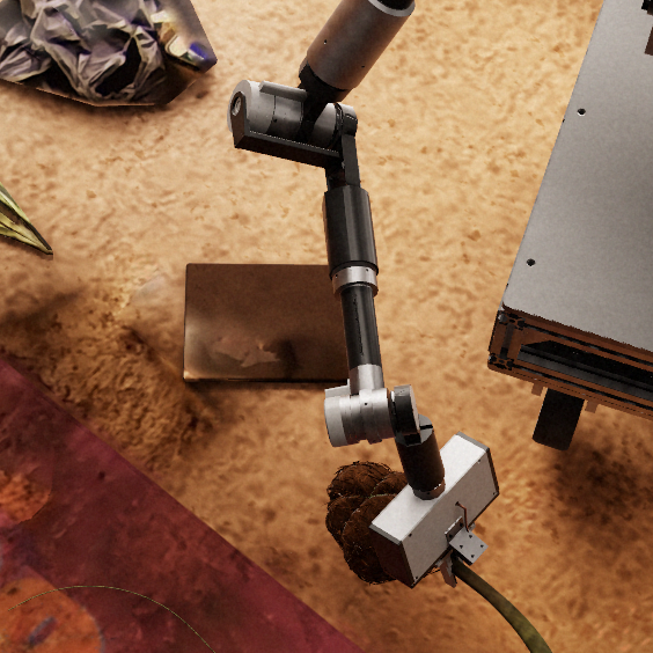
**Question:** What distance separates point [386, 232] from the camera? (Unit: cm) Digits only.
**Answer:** 242

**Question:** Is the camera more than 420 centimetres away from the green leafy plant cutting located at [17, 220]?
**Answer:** No.

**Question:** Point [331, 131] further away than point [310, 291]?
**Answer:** No.

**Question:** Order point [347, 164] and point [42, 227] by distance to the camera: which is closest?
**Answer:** point [347, 164]

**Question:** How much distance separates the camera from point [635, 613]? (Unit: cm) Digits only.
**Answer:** 217

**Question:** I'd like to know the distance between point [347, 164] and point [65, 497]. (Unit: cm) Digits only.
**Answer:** 54

